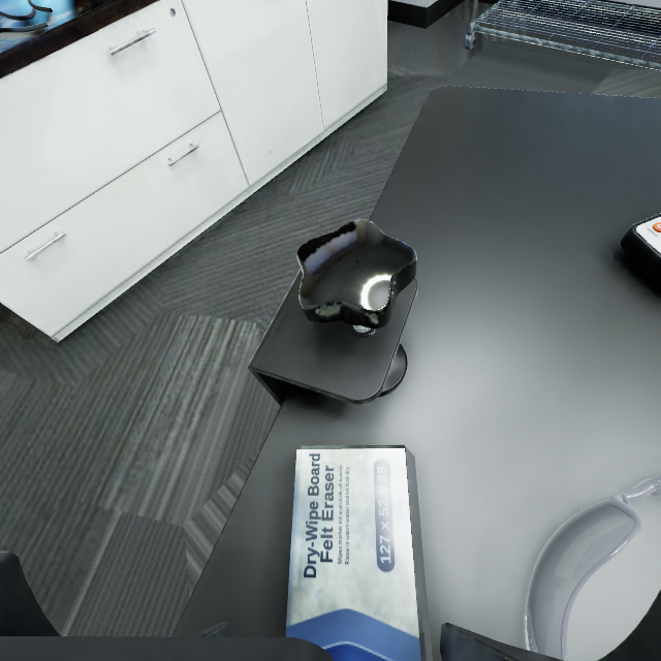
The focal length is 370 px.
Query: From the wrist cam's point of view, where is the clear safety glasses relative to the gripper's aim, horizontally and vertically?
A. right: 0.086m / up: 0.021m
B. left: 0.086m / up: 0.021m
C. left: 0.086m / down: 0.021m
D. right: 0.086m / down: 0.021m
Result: A.
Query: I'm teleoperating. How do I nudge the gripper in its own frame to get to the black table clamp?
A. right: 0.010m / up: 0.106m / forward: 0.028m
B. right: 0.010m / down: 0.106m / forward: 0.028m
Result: A.
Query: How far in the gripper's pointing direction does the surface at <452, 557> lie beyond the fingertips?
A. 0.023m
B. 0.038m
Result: B.
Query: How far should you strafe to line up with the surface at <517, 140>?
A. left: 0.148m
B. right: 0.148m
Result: B.
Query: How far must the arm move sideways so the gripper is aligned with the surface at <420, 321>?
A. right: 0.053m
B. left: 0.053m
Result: A.
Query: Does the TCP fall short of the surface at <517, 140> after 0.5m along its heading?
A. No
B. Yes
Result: A.
